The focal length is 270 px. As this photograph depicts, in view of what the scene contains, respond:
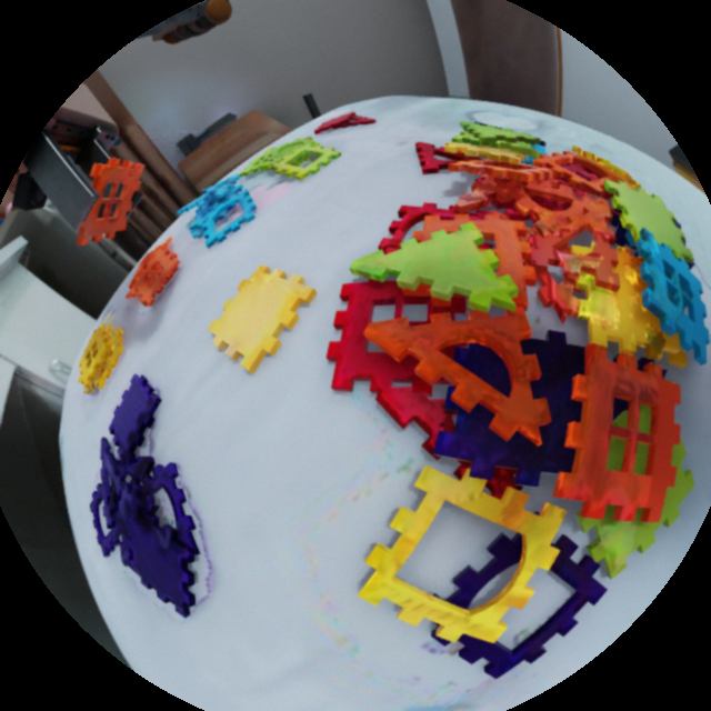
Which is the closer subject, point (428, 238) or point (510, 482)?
point (510, 482)

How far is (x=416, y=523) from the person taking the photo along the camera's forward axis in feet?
0.204

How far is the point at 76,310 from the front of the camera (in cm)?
35.5

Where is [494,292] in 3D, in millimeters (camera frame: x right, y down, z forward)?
(46, -21, 77)

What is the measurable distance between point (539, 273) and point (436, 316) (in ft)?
0.169

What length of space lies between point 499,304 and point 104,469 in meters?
0.241

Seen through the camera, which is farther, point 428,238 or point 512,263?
point 428,238

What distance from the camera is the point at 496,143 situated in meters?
0.113

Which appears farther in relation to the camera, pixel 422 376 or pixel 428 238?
pixel 428 238

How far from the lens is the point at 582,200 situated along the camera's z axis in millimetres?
80

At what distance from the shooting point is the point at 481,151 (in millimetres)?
114

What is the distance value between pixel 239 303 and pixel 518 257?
13.1 centimetres

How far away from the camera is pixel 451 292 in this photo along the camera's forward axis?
8.5 cm

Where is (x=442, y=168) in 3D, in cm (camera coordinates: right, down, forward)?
(5.7, -12.3, 13.8)

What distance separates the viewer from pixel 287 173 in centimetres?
18.5

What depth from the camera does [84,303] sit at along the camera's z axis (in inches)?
17.27

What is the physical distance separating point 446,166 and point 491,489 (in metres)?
0.179
